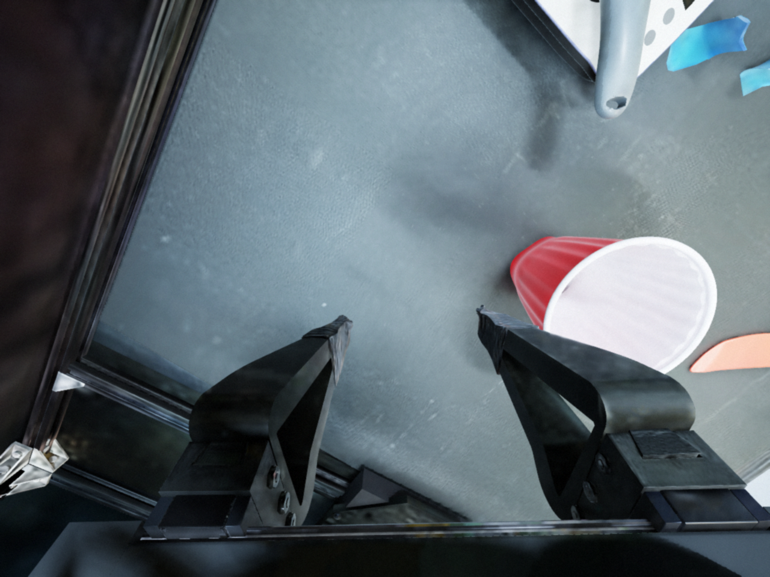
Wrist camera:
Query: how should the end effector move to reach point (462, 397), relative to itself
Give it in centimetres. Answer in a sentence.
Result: Point (462, 397) is 7.1 centimeters to the right, 19.2 centimeters down and 10.7 centimeters forward.
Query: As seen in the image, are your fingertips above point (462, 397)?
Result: Yes.
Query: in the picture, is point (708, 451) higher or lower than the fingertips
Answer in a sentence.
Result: In the picture, point (708, 451) appears lower than the fingertips.
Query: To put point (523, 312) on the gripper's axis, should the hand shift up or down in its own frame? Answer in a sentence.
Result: In gripper coordinates, the vertical direction toward point (523, 312) is down.
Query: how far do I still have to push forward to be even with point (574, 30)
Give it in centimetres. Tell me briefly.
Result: 14.3 centimeters.
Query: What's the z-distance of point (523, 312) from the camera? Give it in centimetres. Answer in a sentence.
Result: That's 30.6 centimeters.
